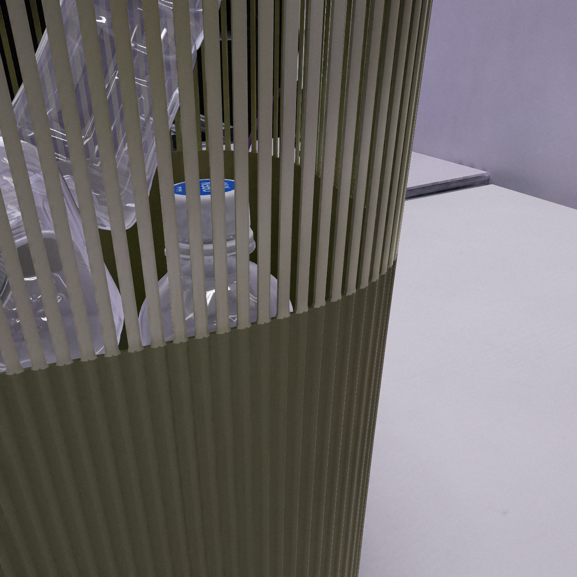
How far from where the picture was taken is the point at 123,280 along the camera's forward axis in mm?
131

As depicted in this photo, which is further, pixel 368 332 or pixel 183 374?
pixel 368 332

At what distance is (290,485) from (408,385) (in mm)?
300

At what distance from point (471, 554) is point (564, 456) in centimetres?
11.1

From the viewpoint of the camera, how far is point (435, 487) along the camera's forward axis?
0.369 meters

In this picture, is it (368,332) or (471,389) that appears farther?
(471,389)

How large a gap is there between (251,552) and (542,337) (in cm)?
41.7

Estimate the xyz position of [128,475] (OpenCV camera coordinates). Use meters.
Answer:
(-0.043, 0.050, 0.158)

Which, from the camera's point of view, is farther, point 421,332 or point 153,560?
point 421,332

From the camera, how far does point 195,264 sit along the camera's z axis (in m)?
0.135

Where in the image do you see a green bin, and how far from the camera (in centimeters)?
(226,428), 16.2 centimeters

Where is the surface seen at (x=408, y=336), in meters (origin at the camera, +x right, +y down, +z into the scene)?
(0.109, 0.044, 0.538)

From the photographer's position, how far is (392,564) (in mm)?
319

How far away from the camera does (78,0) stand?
0.340 ft

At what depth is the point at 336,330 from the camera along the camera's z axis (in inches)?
6.53

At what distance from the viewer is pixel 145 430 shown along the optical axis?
5.99 inches

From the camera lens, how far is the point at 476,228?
2.598ft

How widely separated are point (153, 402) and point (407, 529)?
0.792ft
